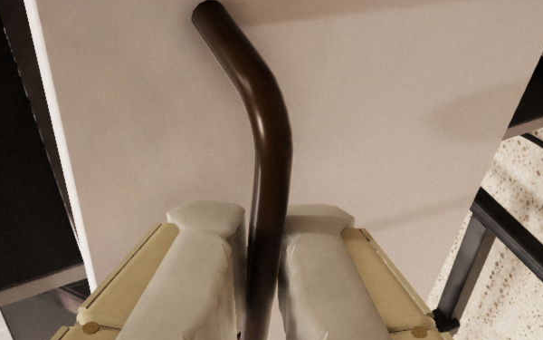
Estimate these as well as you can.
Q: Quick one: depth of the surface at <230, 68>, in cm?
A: I'd say 10.8 cm.
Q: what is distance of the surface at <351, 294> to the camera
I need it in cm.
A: Roughly 10.4 cm from the viewpoint.
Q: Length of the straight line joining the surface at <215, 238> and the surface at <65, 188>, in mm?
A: They're about 348 mm apart.
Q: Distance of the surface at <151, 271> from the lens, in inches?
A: Looks like 4.4 in.
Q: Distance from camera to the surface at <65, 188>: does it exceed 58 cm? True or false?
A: False.
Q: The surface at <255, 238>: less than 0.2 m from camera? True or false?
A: True.
